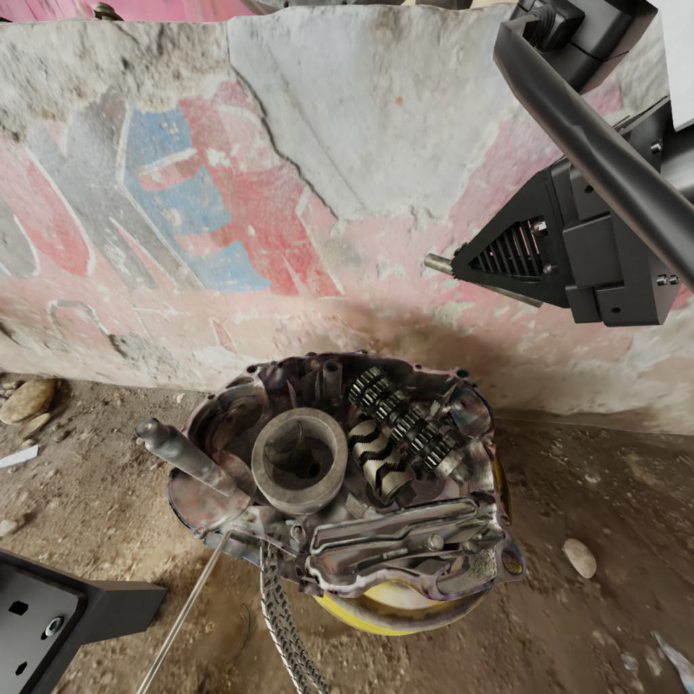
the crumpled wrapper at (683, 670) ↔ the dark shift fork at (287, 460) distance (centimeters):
58
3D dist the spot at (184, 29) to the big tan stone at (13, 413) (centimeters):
84
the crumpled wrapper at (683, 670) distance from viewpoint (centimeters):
29
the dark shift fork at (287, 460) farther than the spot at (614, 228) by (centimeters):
13
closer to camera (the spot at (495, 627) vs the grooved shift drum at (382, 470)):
grooved shift drum at (382, 470)
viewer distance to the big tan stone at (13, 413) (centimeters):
54
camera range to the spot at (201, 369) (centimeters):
54
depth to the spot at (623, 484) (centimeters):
45
